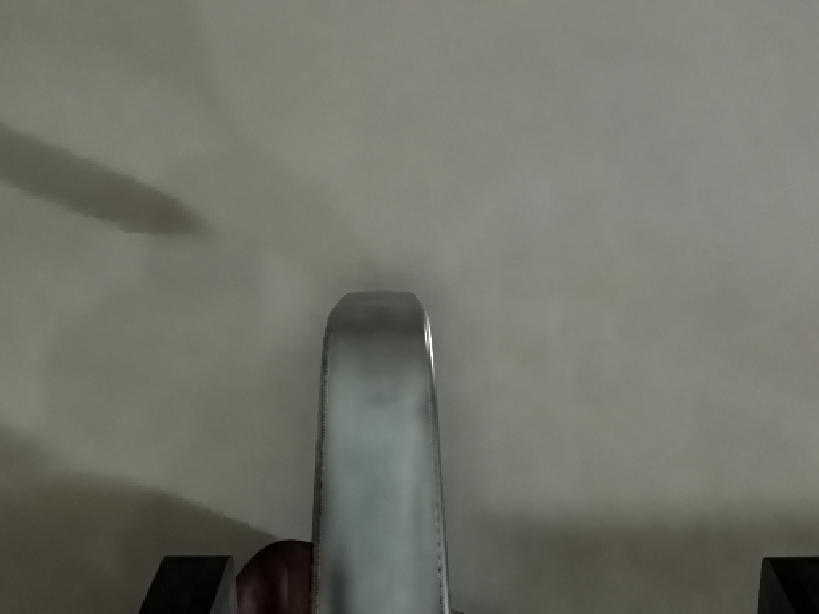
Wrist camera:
Tell me the sideways distance I'd have to cover to line up with pixel column 419, row 496. I need it in metres. -> left by 0.010 m
Tell me the sideways distance I'd have to cover to line up with pixel column 603, row 150. I need it in metres. -> right by 0.036 m
In this camera frame, is pixel column 603, row 150 above or below where the gripper is pointing, i.e. should it move up or down? -> up
how much further does the gripper need to advance to be level with pixel column 603, row 150
I need it in metres. -> 0.152 m
